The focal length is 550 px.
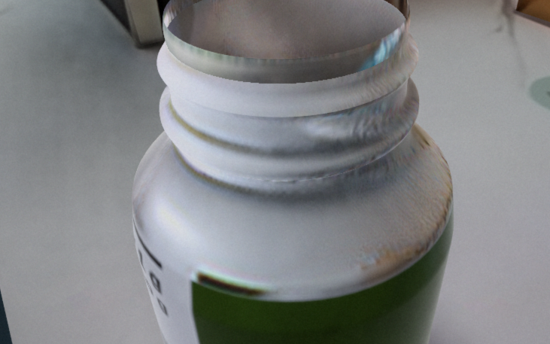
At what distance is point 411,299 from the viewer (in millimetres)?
73

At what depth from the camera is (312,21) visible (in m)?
0.085

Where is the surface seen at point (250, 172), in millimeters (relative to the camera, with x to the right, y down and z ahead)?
(-3, 0, 63)

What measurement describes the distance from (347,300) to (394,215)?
12 mm

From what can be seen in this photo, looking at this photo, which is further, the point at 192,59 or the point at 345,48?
the point at 345,48

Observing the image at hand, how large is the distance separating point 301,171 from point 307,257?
1.1cm

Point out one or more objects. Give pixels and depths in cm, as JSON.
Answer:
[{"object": "open pill bottle", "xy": [250, 261], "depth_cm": 6.6}]

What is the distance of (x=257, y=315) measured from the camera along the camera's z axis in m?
0.068

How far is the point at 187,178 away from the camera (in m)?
0.072

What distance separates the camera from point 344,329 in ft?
0.227

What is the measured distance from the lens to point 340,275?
0.066m

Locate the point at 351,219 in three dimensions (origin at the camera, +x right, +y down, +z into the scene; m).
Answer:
(0.009, 0.006, 0.067)

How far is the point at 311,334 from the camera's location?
69 mm

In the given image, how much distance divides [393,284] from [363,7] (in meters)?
0.039

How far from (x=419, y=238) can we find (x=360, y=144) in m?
0.016

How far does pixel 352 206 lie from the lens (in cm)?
6.7
